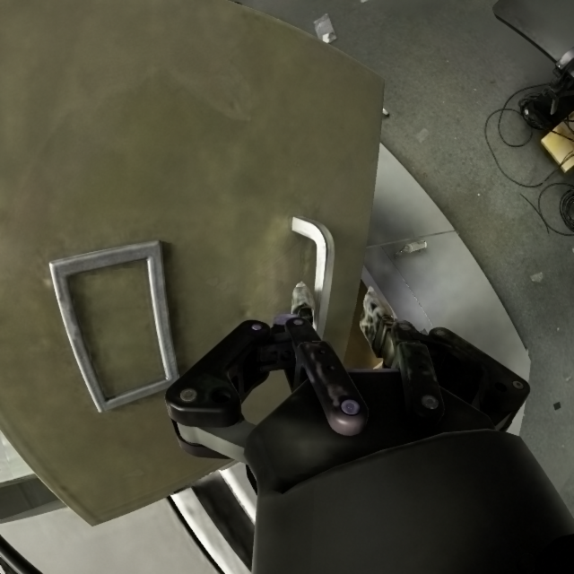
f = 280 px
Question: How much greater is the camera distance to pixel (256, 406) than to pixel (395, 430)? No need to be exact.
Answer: Approx. 6 inches

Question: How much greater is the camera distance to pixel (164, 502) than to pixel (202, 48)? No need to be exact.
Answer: Approx. 7 inches

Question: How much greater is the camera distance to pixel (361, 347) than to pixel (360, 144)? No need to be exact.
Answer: Approx. 10 inches

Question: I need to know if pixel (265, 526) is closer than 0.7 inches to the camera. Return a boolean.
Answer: False

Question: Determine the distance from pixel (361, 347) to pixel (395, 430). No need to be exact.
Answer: Approx. 15 inches

